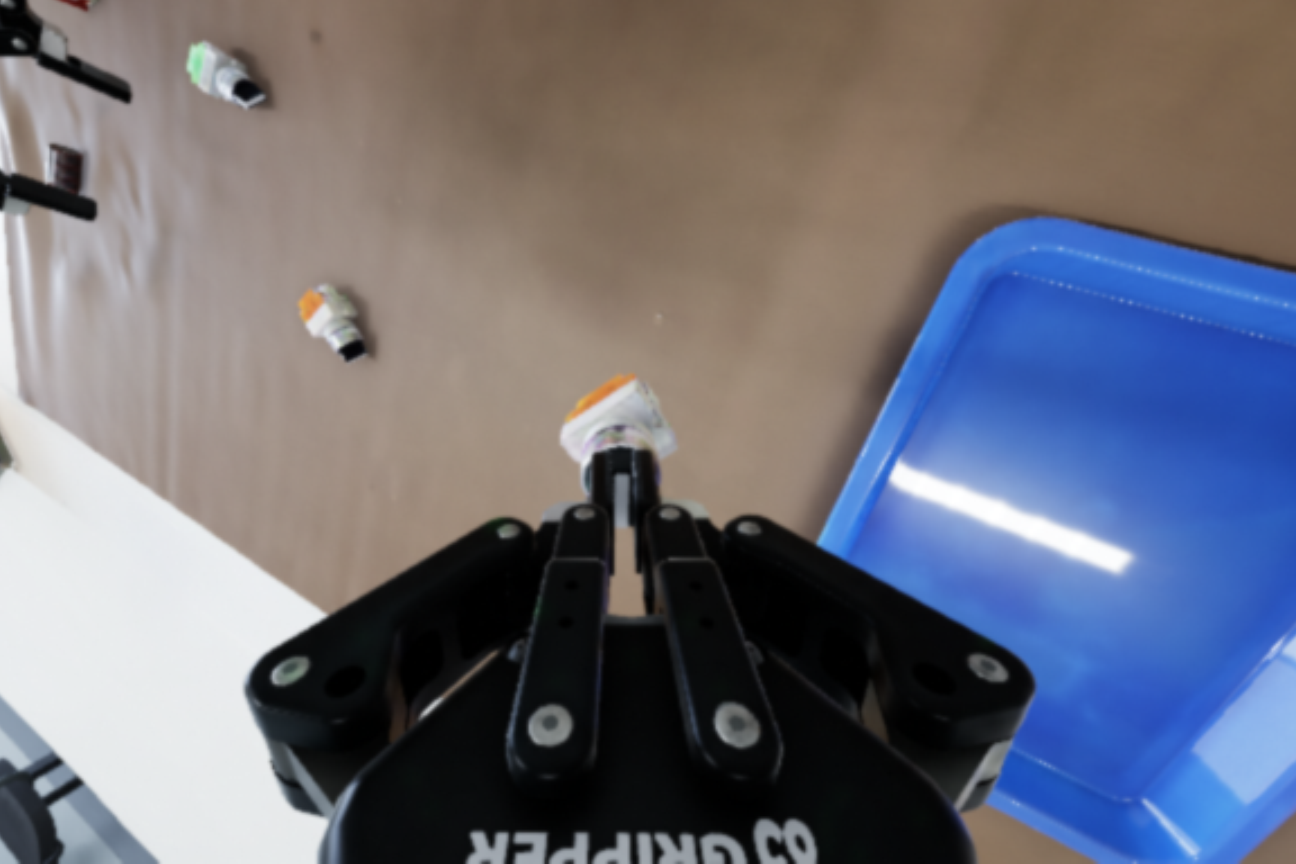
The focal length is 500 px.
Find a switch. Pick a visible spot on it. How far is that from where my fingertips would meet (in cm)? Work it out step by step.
Where the fingertips would meet: at (621, 476), depth ≈ 16.7 cm
Switch: at (320, 307), depth ≈ 47.0 cm
Ahead = object depth - fingertip depth = 47.0 - 16.7 = 30.3 cm
Right of the fingertips ≈ -27.7 cm
Down from the fingertips ≈ -12.2 cm
Straight-line distance = √(ahead² + right² + down²) = √(30.3² + (-27.7)² + (-12.2)²) = 42.8 cm
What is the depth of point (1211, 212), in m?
0.25
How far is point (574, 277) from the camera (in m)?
0.40
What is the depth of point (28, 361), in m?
0.78
